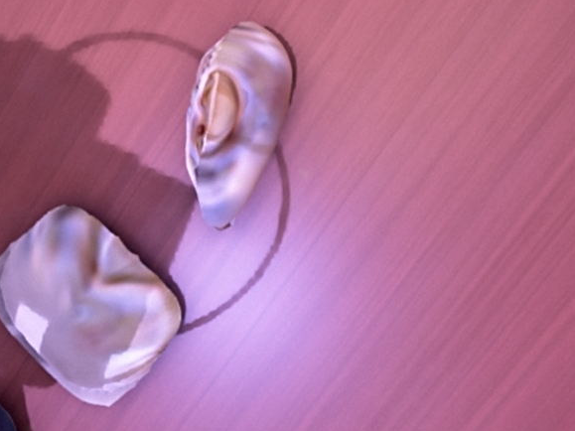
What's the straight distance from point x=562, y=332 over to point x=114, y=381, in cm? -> 21.4 cm
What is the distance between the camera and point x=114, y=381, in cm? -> 17.1 cm
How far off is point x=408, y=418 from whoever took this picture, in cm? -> 20.0 cm
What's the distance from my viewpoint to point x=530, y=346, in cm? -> 19.6 cm
